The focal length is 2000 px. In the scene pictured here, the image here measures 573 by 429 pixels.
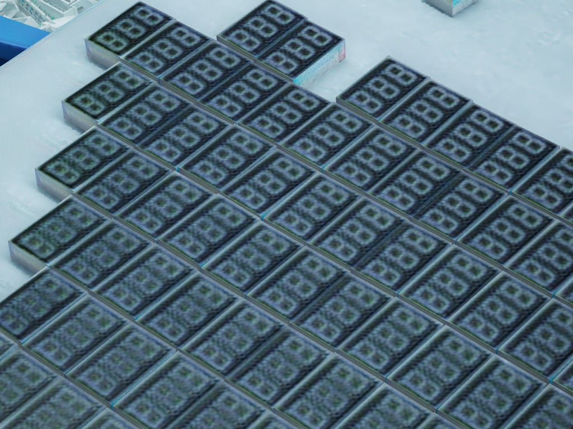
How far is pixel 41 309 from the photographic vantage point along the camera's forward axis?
499mm

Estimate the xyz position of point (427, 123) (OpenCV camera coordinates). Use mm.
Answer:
(38, -25, 545)

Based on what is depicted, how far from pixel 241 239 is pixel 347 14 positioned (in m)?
0.107

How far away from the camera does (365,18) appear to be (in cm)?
59.3

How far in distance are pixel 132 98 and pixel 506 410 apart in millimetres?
151

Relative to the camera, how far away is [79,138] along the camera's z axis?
547 millimetres

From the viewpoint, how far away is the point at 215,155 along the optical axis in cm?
54.0

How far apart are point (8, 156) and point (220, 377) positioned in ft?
0.358

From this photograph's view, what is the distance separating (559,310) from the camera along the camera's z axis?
1.618 feet

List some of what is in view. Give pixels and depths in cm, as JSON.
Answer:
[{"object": "digit displays", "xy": [268, 247], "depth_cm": 51.3}, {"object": "digit display", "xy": [326, 401], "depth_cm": 47.4}]

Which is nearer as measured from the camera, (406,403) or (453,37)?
(406,403)

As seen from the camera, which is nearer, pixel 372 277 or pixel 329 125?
pixel 372 277

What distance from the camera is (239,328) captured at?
0.493m

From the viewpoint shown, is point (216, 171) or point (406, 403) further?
point (216, 171)

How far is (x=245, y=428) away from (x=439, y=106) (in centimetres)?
12.5

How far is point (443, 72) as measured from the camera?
1.880 feet

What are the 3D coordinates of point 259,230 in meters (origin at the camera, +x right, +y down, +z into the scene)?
(-0.007, 0.004, 0.518)

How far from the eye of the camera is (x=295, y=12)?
583mm
